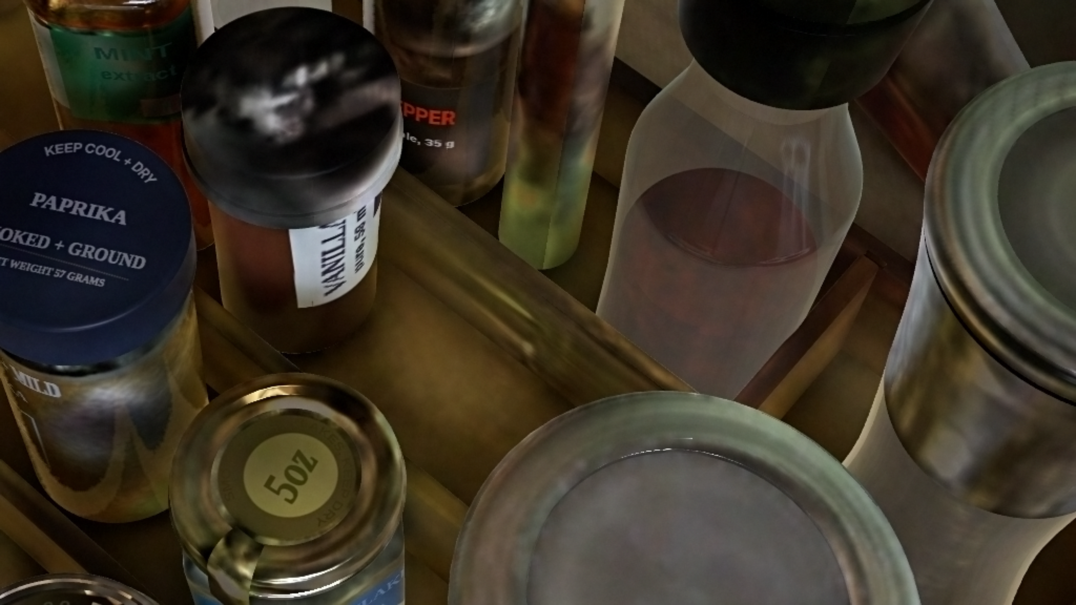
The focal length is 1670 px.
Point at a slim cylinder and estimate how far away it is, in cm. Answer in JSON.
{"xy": [557, 103], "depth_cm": 40.4}
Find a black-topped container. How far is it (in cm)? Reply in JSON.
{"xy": [275, 108], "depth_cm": 38.1}
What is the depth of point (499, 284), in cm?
43.2
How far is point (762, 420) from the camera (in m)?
0.238
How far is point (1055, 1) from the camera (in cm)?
50.0
